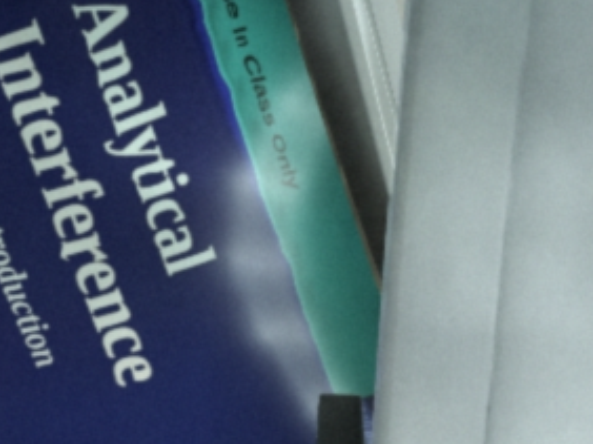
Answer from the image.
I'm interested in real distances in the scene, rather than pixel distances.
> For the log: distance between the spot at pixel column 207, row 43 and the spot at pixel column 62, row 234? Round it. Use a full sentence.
The straight-line distance between the spot at pixel column 207, row 43 and the spot at pixel column 62, row 234 is 7 cm.
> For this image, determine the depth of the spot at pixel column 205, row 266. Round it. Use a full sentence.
The spot at pixel column 205, row 266 lies at roughly 29 cm from the camera.
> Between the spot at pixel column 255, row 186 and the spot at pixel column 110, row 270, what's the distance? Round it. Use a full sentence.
The spot at pixel column 255, row 186 and the spot at pixel column 110, row 270 are 5 cm apart.
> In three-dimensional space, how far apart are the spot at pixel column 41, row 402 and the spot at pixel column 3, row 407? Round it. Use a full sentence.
The distance separating the spot at pixel column 41, row 402 and the spot at pixel column 3, row 407 is roughly 1 cm.
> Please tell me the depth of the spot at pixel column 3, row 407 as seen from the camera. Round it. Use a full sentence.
The spot at pixel column 3, row 407 is at a depth of 31 cm.
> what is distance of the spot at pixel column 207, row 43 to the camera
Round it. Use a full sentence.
The distance between the lens and the spot at pixel column 207, row 43 is 28 cm.
